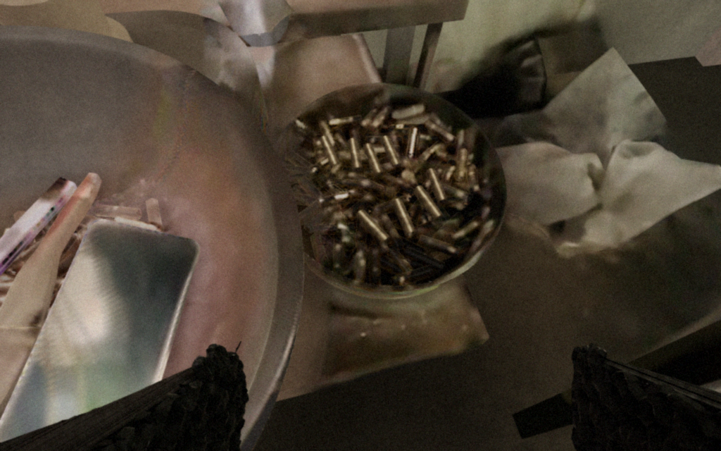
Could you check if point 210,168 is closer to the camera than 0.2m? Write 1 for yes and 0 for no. 0
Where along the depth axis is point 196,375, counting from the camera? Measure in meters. 0.073m
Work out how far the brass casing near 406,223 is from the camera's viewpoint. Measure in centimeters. 34.8cm
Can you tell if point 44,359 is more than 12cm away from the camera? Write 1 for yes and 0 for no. 1
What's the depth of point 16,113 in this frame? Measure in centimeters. 34.0cm
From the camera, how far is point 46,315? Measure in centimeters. 27.2cm
